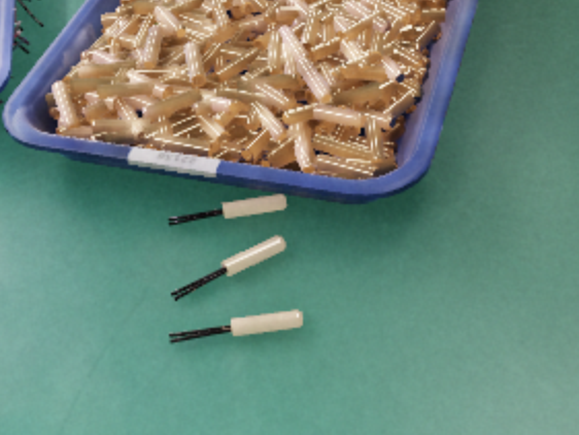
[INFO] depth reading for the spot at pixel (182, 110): 364 mm.
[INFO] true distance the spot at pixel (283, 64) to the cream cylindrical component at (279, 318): 115 mm.
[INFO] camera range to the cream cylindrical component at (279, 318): 301 mm.
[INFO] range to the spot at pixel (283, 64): 371 mm.
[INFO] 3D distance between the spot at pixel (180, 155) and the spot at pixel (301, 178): 46 mm.
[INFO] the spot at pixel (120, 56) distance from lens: 380 mm.
